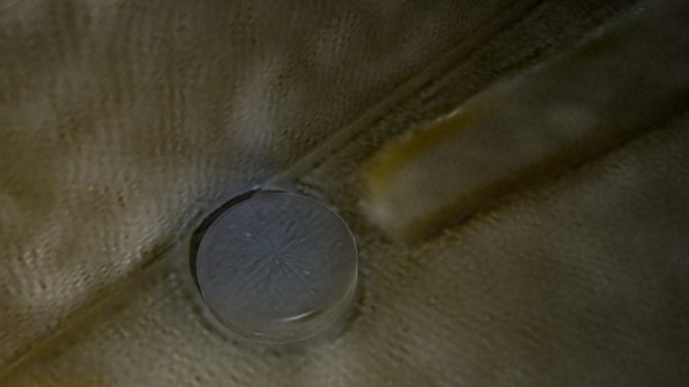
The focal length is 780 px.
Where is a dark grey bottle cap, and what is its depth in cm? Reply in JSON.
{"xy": [298, 272], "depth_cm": 14.3}
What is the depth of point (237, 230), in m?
0.150
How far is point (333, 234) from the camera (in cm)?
14.7
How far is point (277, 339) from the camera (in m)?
0.143
